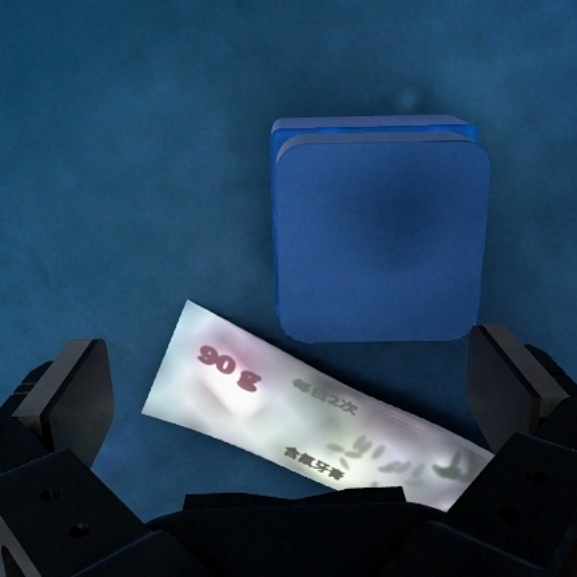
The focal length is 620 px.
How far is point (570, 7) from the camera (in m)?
0.20
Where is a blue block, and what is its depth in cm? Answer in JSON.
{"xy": [390, 274], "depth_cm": 18.2}
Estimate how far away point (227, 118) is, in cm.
21.7
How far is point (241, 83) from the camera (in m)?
0.21
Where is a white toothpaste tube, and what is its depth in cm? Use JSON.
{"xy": [257, 406], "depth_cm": 24.6}
